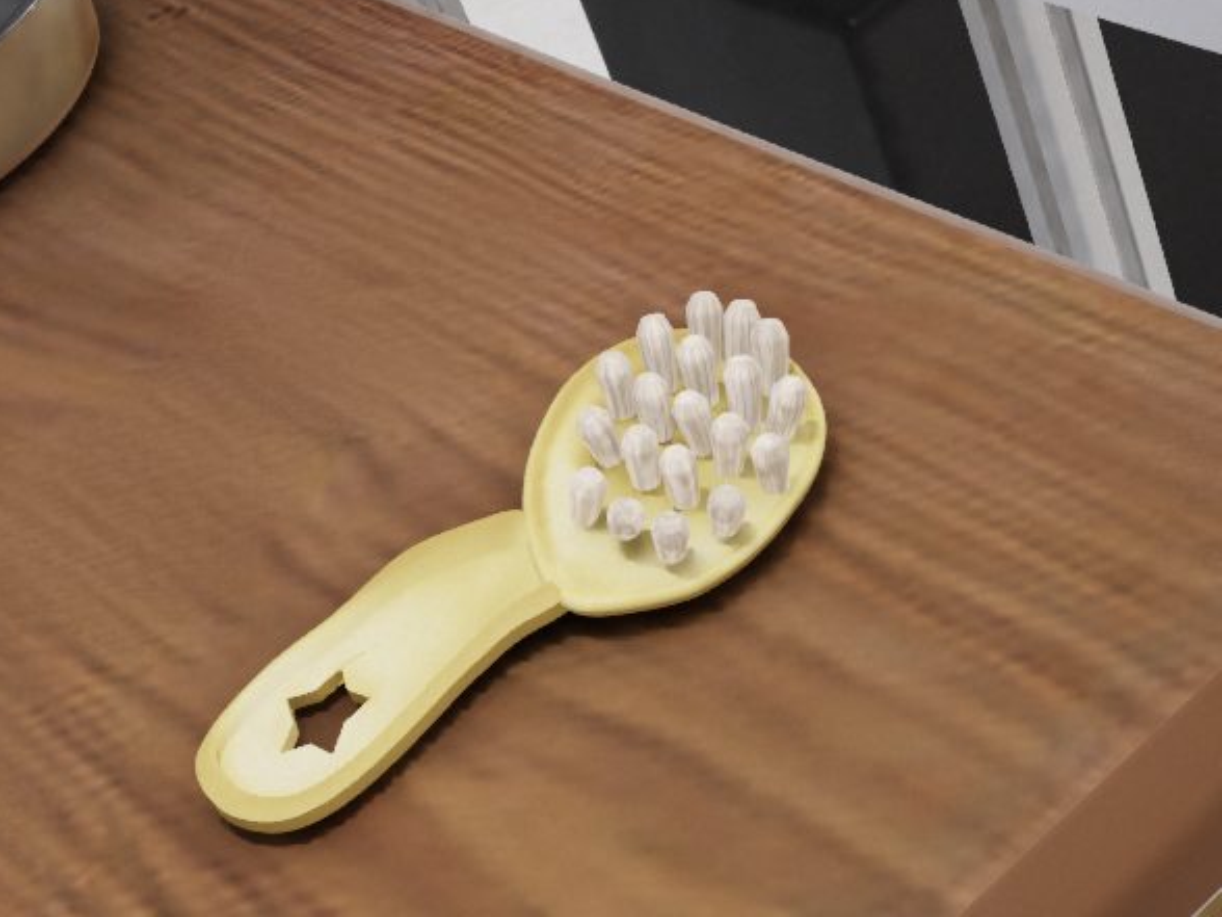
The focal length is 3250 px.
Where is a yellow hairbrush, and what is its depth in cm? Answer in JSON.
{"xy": [738, 416], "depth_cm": 44.7}
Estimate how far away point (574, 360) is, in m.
0.498
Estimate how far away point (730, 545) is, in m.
0.443
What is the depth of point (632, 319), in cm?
50.1
